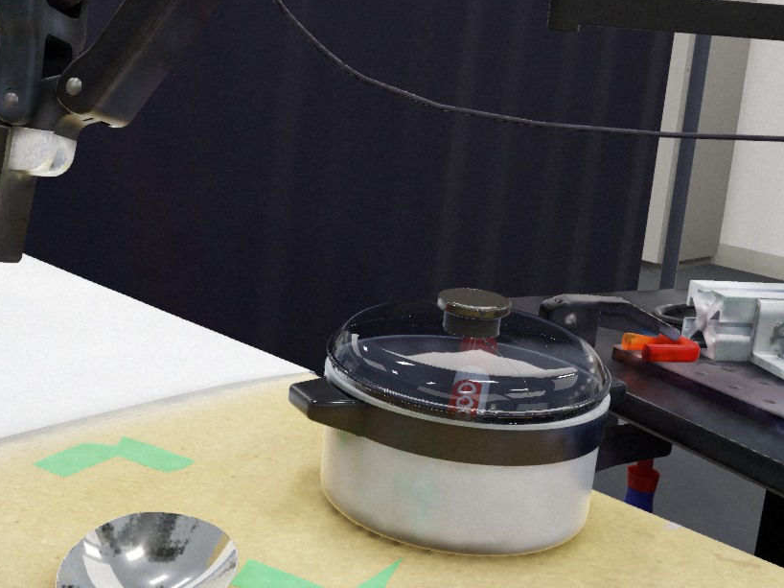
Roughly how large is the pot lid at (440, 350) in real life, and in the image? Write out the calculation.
Real span: about 11.8 cm
Opposite edges: (334, 332), (611, 379)
Apparent span = sqrt((611 - 334)^2 + (379 - 332)^2) = 281 px
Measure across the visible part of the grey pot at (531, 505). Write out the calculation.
Real span: about 11.6 cm
Opposite edges: (322, 451), (595, 469)
Apparent span = sqrt((595 - 322)^2 + (469 - 451)^2) = 274 px
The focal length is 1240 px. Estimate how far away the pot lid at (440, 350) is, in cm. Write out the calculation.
Distance = focal length * real span / apparent span = 1240 * 11.8 / 281 = 52.1 cm
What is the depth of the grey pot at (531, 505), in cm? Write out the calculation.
Distance = focal length * real span / apparent span = 1240 * 11.6 / 274 = 52.5 cm
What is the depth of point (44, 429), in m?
0.611
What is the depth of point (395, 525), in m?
0.511
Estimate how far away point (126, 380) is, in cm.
66.4
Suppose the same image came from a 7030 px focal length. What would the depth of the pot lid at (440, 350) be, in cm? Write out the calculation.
Distance = focal length * real span / apparent span = 7030 * 11.8 / 281 = 295.2 cm
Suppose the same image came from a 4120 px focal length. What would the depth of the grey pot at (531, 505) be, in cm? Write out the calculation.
Distance = focal length * real span / apparent span = 4120 * 11.6 / 274 = 174.4 cm
